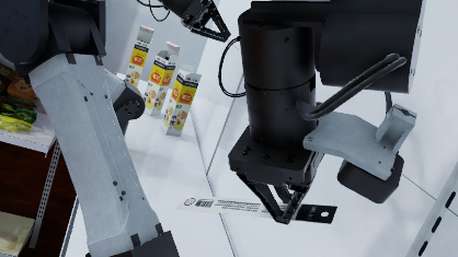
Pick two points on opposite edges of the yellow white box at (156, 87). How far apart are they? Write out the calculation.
Physical span ≈ 22.7 cm
Endpoints: (148, 115), (171, 42)
Apparent span = sqrt((171 - 148)^2 + (115 - 42)^2) = 77 px
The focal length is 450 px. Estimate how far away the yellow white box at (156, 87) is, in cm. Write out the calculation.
Distance = focal length * physical span / apparent span = 450 * 22.7 / 77 = 132.7 cm
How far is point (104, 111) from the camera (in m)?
0.445
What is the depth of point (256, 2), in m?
0.337
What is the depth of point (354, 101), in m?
0.554
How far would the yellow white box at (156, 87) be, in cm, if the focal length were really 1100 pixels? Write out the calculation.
Distance = focal length * physical span / apparent span = 1100 * 22.7 / 77 = 324.3 cm
